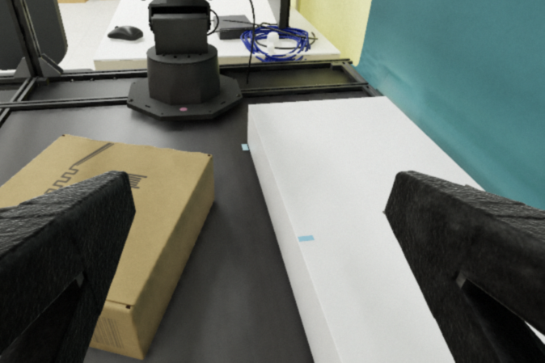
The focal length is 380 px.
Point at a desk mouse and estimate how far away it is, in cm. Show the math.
Position in the image: (134, 34)
Edge pixels: (111, 30), (142, 35)
Apparent size = sqrt((142 - 111)^2 + (35 - 30)^2) = 31 px
Real size: about 9.6 cm
Depth = focal length * real size / apparent size = 380 * 9.6 / 31 = 117.7 cm
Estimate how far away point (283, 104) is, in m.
0.56
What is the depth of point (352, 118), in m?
0.53
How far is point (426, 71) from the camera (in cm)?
58.8
